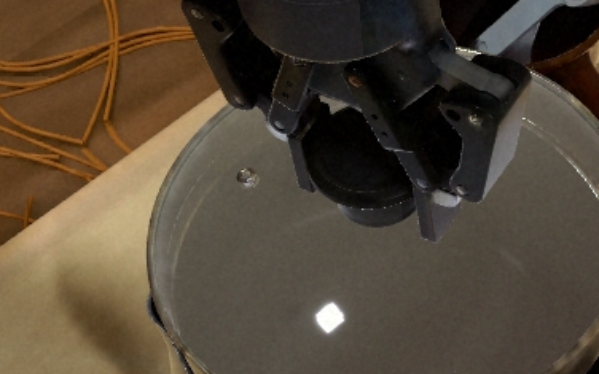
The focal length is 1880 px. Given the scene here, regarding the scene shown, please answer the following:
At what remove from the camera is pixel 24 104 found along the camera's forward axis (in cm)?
194.5

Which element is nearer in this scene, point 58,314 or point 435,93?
point 435,93

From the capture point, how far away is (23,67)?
1957 millimetres

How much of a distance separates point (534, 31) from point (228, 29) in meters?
0.249

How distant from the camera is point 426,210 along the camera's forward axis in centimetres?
74.2

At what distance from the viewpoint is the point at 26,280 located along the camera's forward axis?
92.6 centimetres

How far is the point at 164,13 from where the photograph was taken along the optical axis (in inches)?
79.16

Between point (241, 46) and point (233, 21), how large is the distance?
27 millimetres

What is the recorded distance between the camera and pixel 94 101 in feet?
6.387

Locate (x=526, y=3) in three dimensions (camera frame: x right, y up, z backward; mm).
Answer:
(110, 89, -916)

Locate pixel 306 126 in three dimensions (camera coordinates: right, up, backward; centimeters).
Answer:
(0.3, 2.4, -76.0)

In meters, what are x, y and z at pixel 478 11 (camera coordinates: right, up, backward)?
(0.092, 0.090, -0.968)

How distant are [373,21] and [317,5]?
0.022m

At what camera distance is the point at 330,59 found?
2.155 feet

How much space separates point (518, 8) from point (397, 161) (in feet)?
0.660

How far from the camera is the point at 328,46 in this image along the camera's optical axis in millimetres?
651

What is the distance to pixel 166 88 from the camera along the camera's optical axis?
6.415 ft

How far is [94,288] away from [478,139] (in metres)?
0.303

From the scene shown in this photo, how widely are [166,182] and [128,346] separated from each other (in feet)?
0.383
